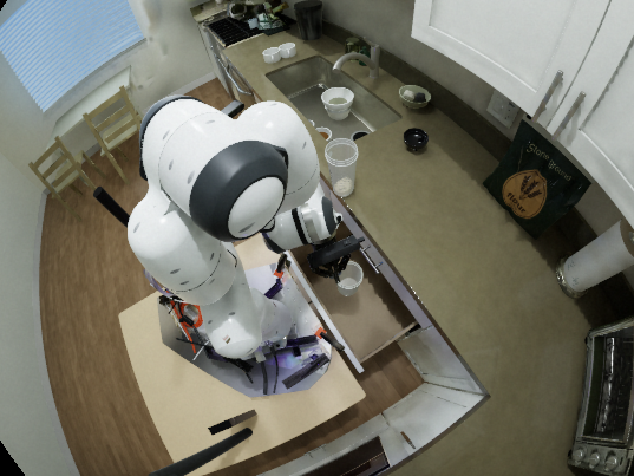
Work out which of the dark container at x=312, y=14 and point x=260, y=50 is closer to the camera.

The dark container at x=312, y=14 is the nearer one.

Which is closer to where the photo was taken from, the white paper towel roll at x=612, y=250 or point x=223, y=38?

Going with the white paper towel roll at x=612, y=250.

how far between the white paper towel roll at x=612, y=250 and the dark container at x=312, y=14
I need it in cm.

approx 178 cm

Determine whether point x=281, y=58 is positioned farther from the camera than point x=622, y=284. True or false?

True.

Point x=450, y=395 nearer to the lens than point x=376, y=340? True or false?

True.

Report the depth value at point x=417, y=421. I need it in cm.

Point x=417, y=421 sits about 83 cm away.

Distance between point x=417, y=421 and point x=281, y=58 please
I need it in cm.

roughly 188 cm

